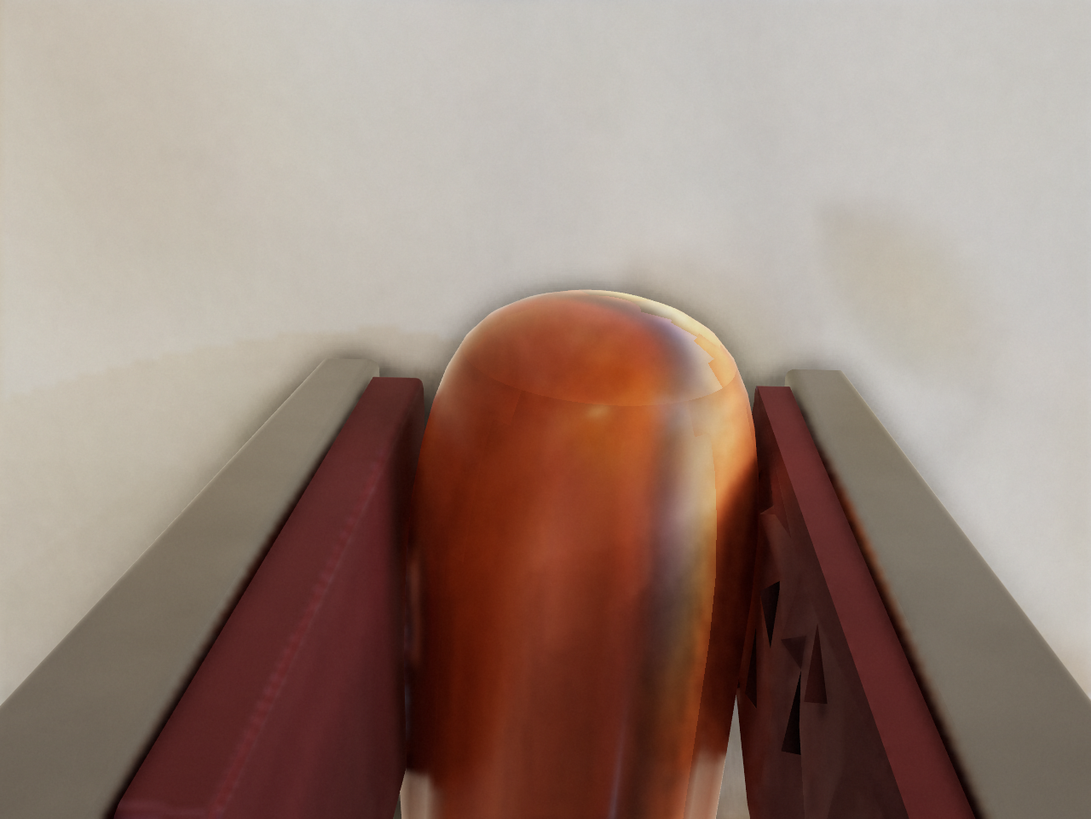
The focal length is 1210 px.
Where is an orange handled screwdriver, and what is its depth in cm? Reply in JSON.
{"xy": [588, 687], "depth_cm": 6.1}
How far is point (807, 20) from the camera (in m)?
0.07
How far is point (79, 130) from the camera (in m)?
0.07
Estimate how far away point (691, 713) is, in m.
0.06
